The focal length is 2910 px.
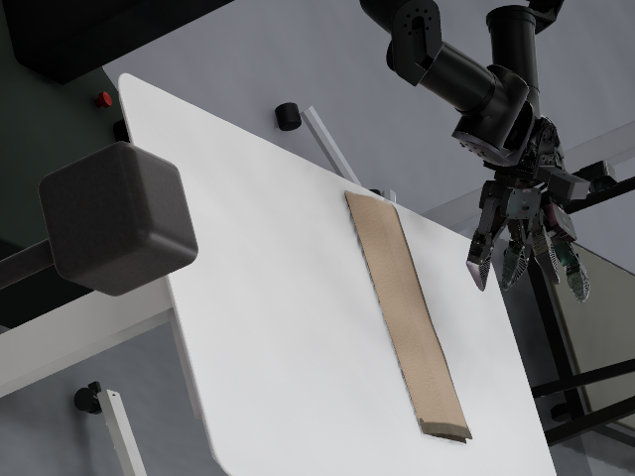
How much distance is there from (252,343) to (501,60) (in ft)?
3.247

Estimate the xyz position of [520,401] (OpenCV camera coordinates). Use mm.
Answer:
(334, 269, 4802)

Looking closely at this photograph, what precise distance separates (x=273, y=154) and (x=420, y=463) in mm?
507

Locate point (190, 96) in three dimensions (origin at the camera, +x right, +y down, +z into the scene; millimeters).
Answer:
(-267, -298, 6144)

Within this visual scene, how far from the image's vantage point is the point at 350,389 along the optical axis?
4.203 m

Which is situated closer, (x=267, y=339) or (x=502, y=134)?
(x=267, y=339)

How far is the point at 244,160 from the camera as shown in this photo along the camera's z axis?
13.773 ft

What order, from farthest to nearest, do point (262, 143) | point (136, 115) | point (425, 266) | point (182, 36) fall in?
point (182, 36) > point (425, 266) > point (262, 143) > point (136, 115)

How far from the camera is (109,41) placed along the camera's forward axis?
4762 mm

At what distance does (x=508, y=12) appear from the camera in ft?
15.723

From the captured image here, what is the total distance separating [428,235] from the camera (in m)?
4.734

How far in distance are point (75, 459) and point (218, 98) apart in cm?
138.1

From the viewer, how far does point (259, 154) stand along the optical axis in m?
4.255

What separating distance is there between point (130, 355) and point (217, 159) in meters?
1.373

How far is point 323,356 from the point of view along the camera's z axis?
416.5 centimetres

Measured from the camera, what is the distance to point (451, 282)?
15.565 ft

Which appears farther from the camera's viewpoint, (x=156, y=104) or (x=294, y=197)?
(x=294, y=197)
